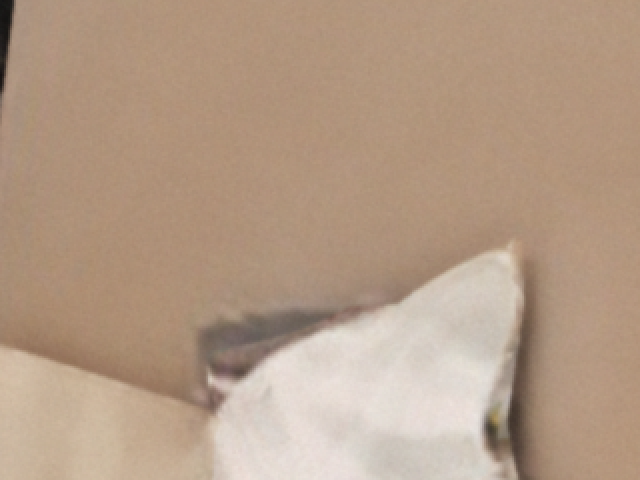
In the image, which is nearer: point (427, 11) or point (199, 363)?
point (427, 11)

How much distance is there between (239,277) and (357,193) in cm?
2.1

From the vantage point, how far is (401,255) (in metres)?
0.20

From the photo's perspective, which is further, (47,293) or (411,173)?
(47,293)

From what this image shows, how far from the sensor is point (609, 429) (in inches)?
6.92

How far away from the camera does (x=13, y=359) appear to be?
23.0 cm

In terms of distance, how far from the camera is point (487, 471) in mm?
179

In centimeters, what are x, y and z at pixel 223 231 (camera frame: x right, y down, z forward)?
(-1.2, -0.1, 21.4)

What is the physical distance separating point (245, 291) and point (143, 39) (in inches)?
1.43

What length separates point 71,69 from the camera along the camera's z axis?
23.2cm

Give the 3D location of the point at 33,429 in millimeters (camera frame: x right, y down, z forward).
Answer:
(-37, 25, 227)

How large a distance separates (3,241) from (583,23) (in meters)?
0.10

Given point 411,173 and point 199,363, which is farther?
point 199,363

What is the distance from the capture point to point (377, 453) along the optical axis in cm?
18.8

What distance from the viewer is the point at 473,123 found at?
0.616 feet

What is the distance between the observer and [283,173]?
0.21 m

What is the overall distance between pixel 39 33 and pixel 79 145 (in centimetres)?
1.7
